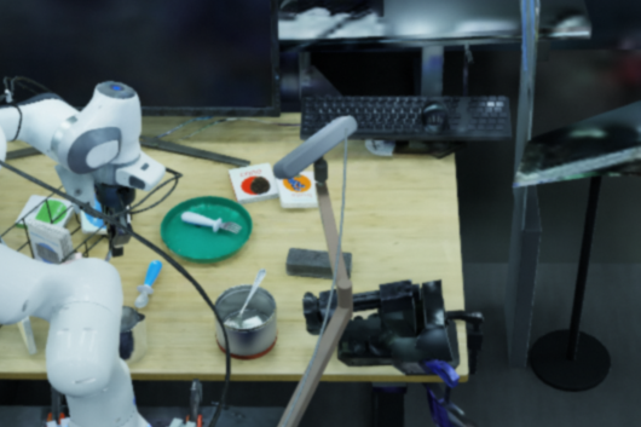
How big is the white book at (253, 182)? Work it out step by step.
Real size ≈ 8.9 cm
Opposite edges: (232, 187), (274, 179)
Apparent size = √((274 − 232)² + (187 − 179)²) = 43 px
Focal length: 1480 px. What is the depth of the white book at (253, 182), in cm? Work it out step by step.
Depth = focal length × real size ÷ apparent size = 1480 × 8.9 ÷ 43 = 306.3 cm
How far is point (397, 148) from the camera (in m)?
3.121
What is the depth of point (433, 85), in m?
4.178
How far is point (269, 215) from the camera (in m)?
3.010
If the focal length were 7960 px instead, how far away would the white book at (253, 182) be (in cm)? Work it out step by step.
Depth = focal length × real size ÷ apparent size = 7960 × 8.9 ÷ 43 = 1647.5 cm
